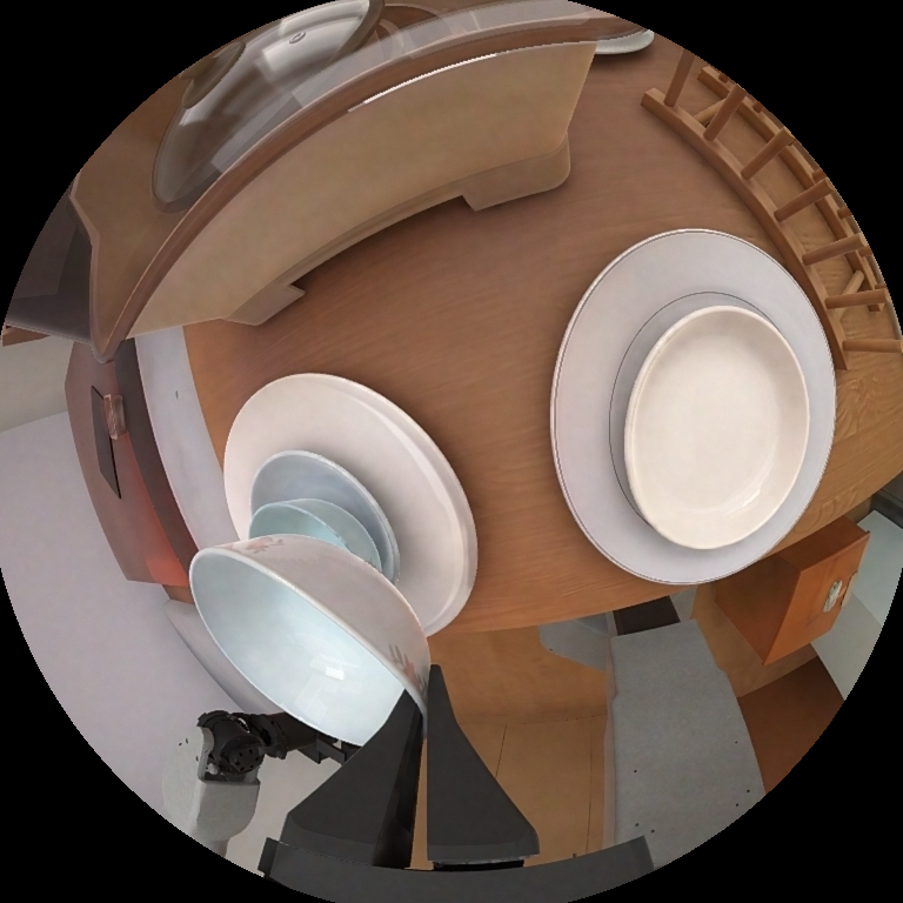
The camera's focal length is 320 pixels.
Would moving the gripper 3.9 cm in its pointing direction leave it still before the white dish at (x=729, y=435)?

yep

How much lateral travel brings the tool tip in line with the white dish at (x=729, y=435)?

right: 193 mm

